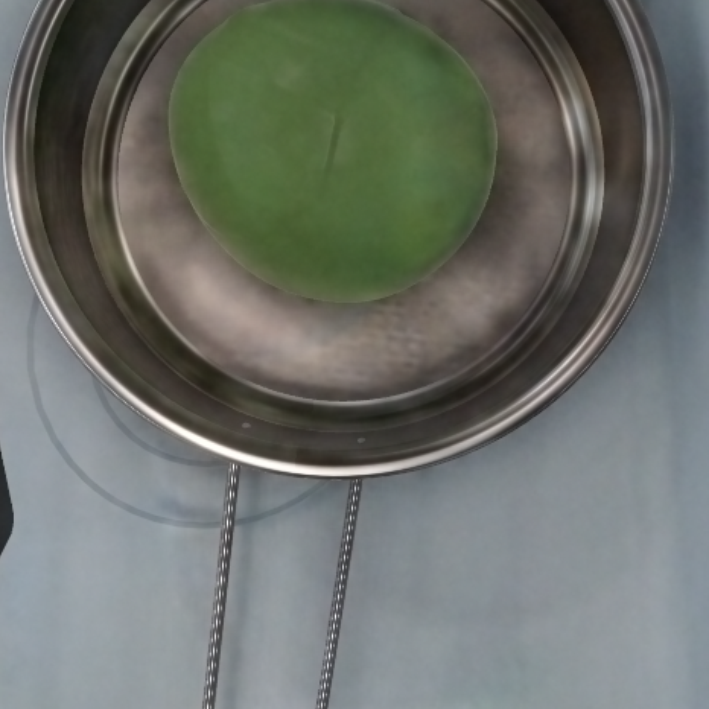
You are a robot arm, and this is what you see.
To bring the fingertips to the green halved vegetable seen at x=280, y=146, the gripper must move 0.6 in left, 0.1 in up and 2.8 in forward.
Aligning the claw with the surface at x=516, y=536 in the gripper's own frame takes 0.9 in right and 2.7 in down.
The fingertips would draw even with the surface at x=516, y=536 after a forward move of 2.8 in.
